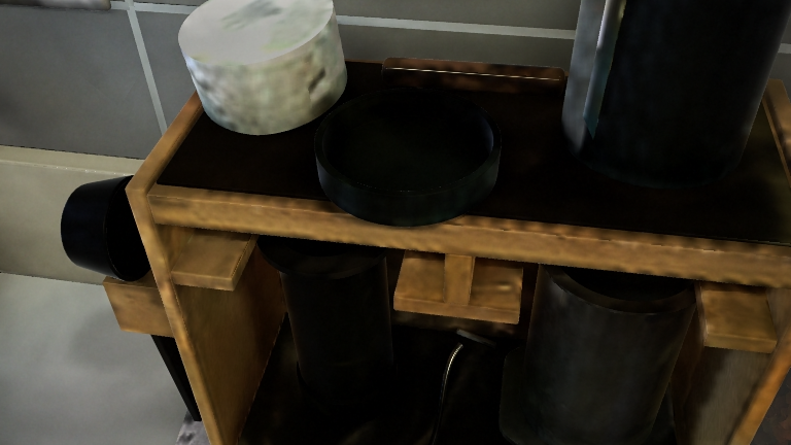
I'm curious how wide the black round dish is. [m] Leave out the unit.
0.066
